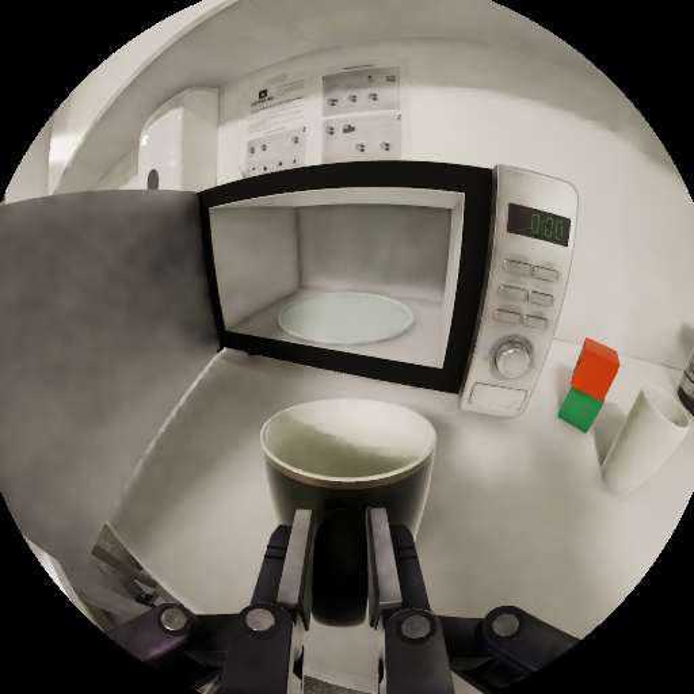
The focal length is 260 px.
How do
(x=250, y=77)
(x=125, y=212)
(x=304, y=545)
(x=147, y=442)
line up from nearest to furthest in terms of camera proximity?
(x=304, y=545)
(x=125, y=212)
(x=147, y=442)
(x=250, y=77)

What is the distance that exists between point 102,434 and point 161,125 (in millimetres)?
751

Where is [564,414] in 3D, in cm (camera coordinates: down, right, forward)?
(8.4, 27.3, 23.6)

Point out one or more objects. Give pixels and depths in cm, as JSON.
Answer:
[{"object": "red block", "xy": [587, 377], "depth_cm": 20.1}, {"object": "microwave glass plate", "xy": [362, 324], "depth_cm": 35.5}, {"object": "white cup", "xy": [616, 457], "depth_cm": 13.6}, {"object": "grey microwave oven", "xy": [172, 286], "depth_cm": 24.3}, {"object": "green block", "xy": [583, 418], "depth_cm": 21.2}]

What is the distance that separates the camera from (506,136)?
0.309 m

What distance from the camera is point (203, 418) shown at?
26.1 centimetres

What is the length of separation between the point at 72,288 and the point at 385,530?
23.5 centimetres

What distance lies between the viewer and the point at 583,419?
0.212 m

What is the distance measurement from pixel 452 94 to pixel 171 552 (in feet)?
2.476

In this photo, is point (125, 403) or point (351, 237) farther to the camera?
point (351, 237)

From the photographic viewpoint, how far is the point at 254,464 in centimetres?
21.2

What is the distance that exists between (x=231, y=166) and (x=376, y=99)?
400 millimetres

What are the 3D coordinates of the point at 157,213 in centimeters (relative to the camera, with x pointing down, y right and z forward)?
(-14.0, -19.8, 19.5)

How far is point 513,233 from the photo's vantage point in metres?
0.163

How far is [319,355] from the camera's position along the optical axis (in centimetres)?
31.2

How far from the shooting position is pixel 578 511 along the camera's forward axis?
13.2 cm

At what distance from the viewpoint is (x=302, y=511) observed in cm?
7.0

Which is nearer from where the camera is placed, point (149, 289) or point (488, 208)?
point (488, 208)
